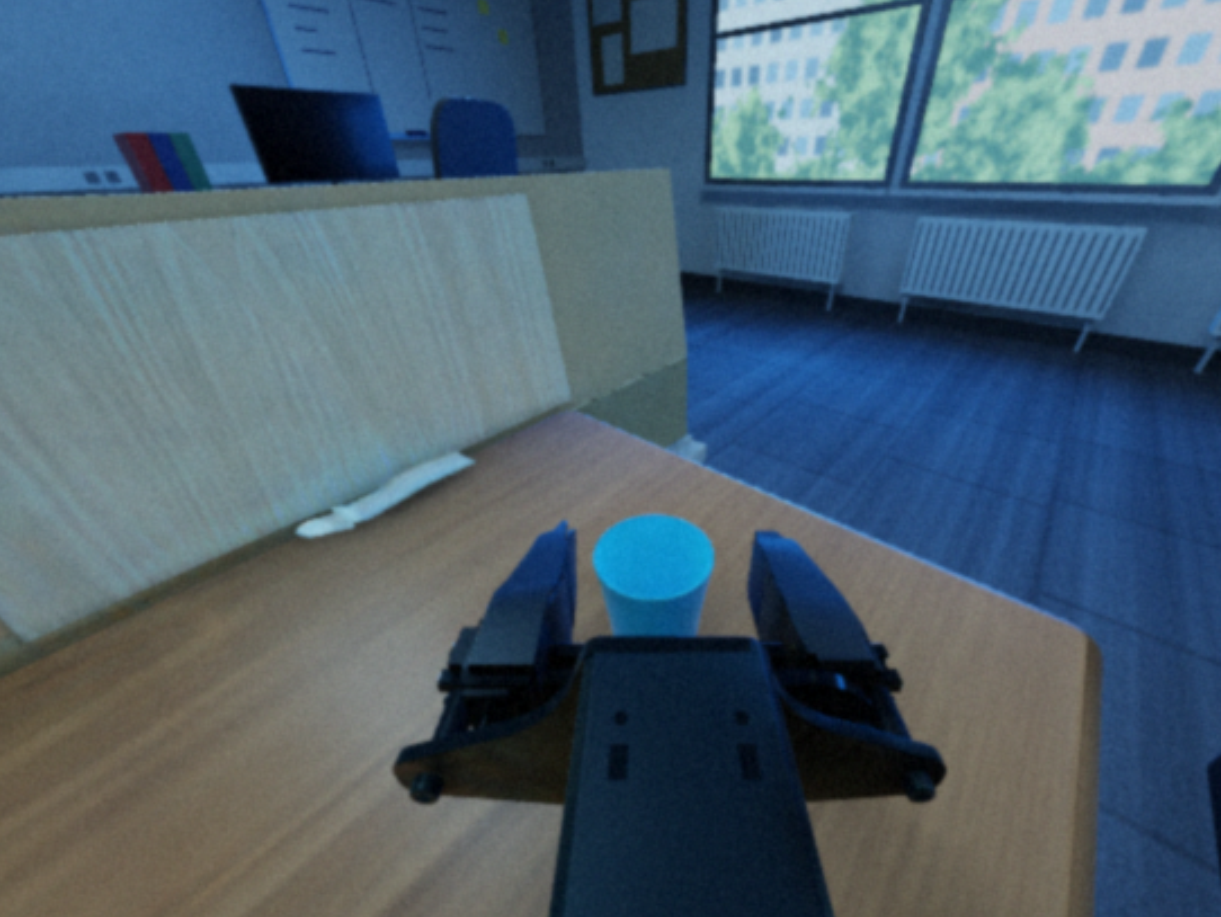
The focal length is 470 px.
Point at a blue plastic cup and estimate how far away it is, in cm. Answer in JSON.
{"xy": [652, 600], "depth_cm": 15.2}
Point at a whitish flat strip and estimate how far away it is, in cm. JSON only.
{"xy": [393, 492], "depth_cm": 28.8}
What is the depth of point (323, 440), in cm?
26.4
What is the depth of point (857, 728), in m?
0.08
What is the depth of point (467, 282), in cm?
30.6
